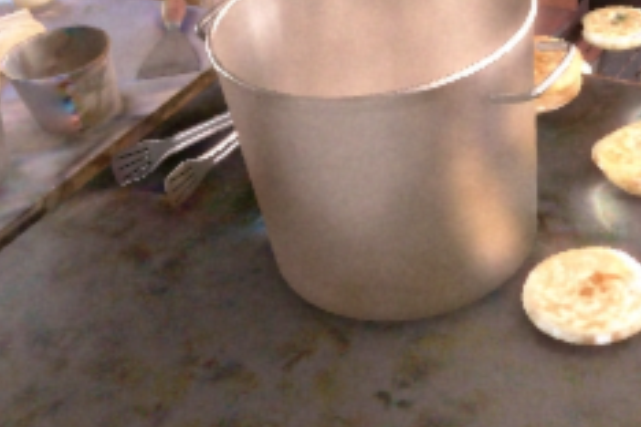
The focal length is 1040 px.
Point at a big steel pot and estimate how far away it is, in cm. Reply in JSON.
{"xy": [434, 201], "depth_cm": 88.1}
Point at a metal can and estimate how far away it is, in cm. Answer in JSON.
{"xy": [56, 67], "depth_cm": 139.5}
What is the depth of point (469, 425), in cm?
86.7
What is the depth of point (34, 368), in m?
0.98
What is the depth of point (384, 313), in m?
0.96
